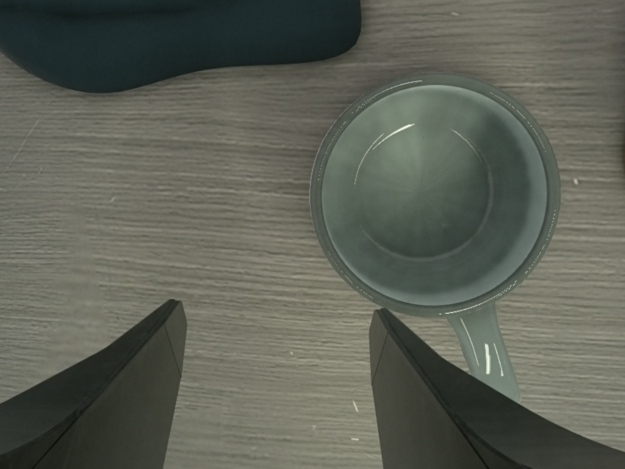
Camera-to-grey-green cup at pixel (486, 179) range in millimeters? Format: JSON
Answer: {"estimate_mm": 267}
How far is point (200, 112) located from the grey-green cup at pixel (486, 179) in millimeters? Format: JSON
Answer: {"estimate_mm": 143}
Find the distance between point (494, 160) and the camera. Report lengths in millimeters. Format: JSON
Answer: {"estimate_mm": 263}
Judge whether point (200, 112) lies more than 220 mm away from the camera. Format: JSON
Answer: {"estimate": true}
Find the distance between point (542, 270) and the camera. Report lengths in millimeters. Format: JSON
Answer: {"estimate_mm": 281}
Can you tell how far point (545, 75) is from the camera in millimeters? Format: JSON
Answer: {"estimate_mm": 273}
Need depth of point (361, 366) from the camera. Report lengths in millimeters. Format: JSON
Answer: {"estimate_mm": 297}
Estimate depth: point (171, 264). Report lengths in millimeters. Format: JSON
Answer: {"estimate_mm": 306}
